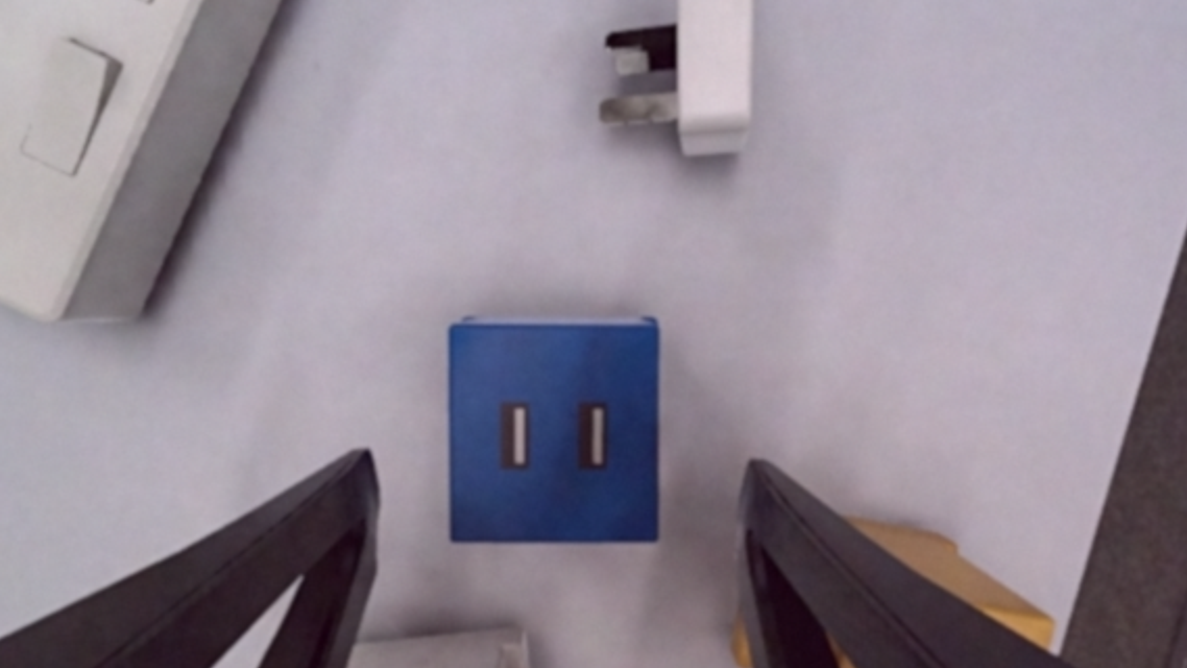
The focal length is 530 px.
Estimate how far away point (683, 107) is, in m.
0.12
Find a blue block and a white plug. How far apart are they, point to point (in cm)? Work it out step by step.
Blue block: pixel (564, 418), depth ≈ 10.8 cm
White plug: pixel (722, 17), depth ≈ 11.3 cm
Difference across the image ≈ 9.1 cm
Depth difference = 11.3 - 10.8 = 0.5 cm
Straight-line distance = sqrt(difference across the image^2 + depth difference^2) = sqrt(9.1^2 + 0.5^2) = 9.1 cm
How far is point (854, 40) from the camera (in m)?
0.15
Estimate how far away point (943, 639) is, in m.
0.05
